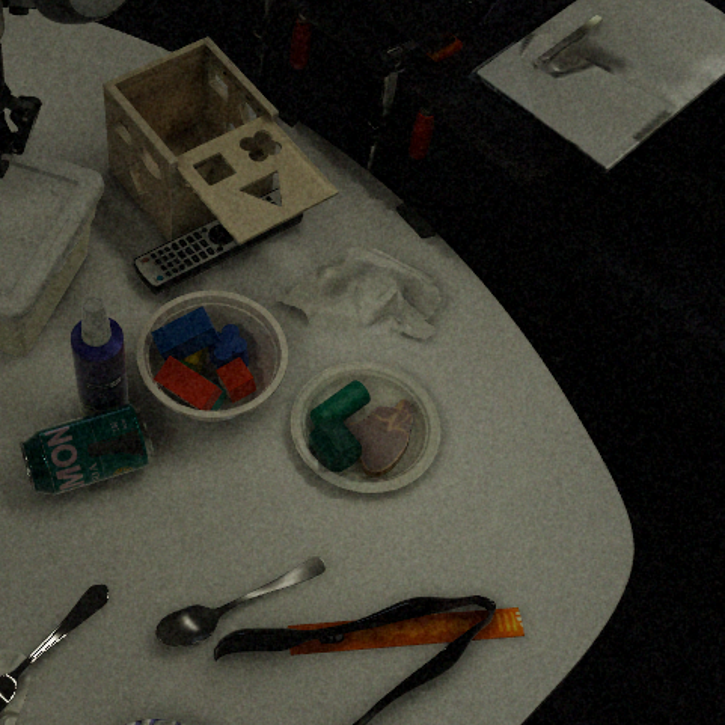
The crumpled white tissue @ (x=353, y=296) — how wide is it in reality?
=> 0.09 meters
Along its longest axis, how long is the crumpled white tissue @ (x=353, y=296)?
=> 0.15 meters
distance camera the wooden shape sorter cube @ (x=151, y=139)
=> 1.38 meters
